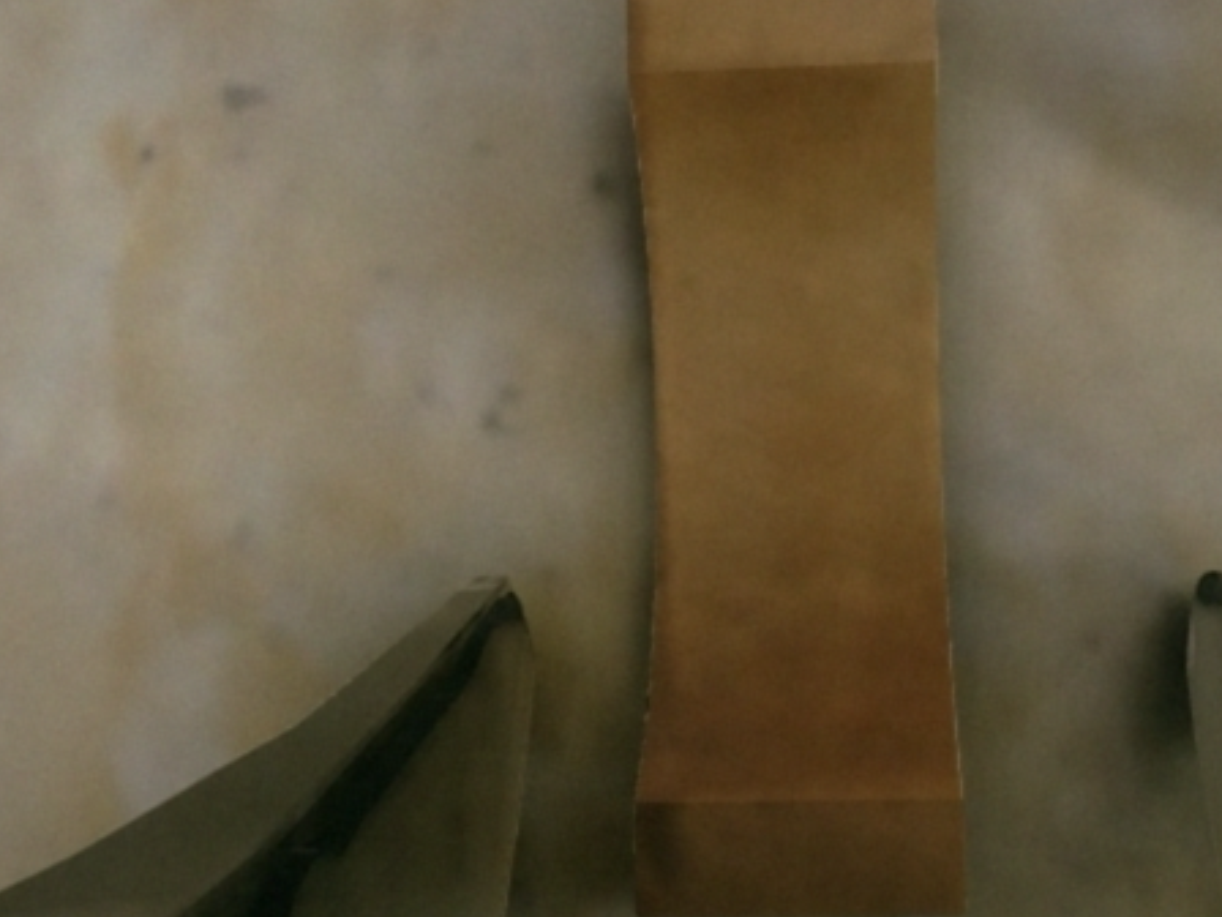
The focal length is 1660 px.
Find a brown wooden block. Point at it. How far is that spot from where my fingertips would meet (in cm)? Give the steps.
Where the fingertips would meet: at (855, 575), depth ≈ 14.2 cm
Brown wooden block: at (786, 648), depth ≈ 14.1 cm
Ahead = object depth - fingertip depth = 14.1 - 14.2 = -0.1 cm
Right of the fingertips ≈ -0.6 cm
Down from the fingertips ≈ 0.6 cm
Straight-line distance = sqrt(ahead^2 + right^2 + down^2) = sqrt((-0.1)^2 + (-0.6)^2 + 0.6^2) = 0.9 cm
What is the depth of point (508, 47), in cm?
16.4
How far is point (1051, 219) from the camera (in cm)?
15.8
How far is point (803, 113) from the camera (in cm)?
13.9
